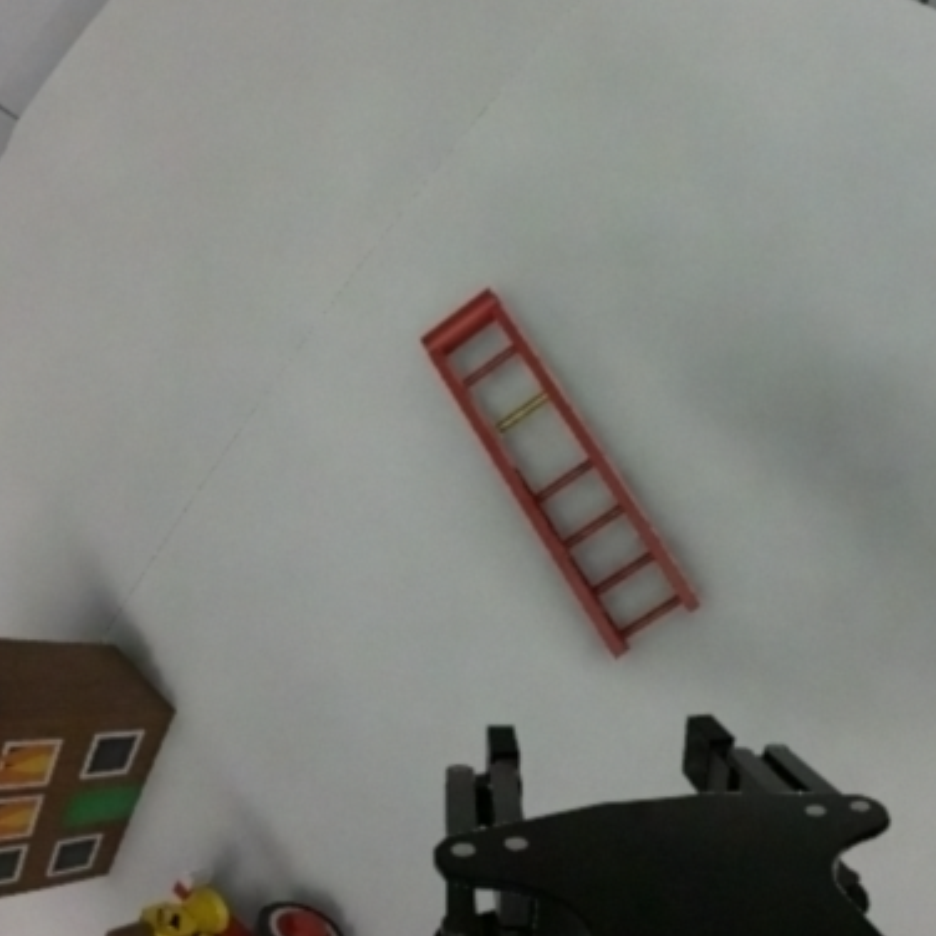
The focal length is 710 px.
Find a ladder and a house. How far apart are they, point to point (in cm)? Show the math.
Ladder: pixel (571, 571), depth: about 28.5 cm
House: pixel (11, 780), depth: about 27.5 cm
Difference across the image: about 30.0 cm
Depth difference = 28.5 - 27.5 = 1.0 cm
Straight-line distance = sqrt(difference across the image^2 + depth difference^2) = sqrt(30.0^2 + 1.0^2) = 30.0 cm
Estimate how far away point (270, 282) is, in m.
0.428
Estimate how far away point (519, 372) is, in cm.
34.1
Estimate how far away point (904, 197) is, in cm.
28.2
